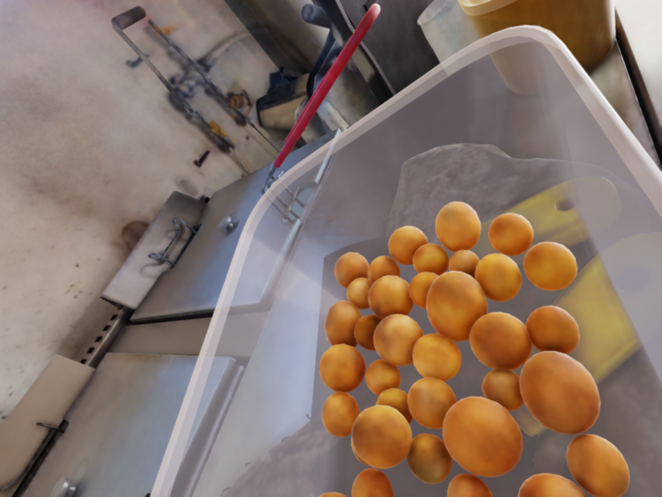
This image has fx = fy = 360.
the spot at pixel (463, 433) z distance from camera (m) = 0.125
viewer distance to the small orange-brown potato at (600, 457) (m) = 0.107
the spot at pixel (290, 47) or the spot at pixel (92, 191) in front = spot at pixel (92, 191)
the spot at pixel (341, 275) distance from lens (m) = 0.230
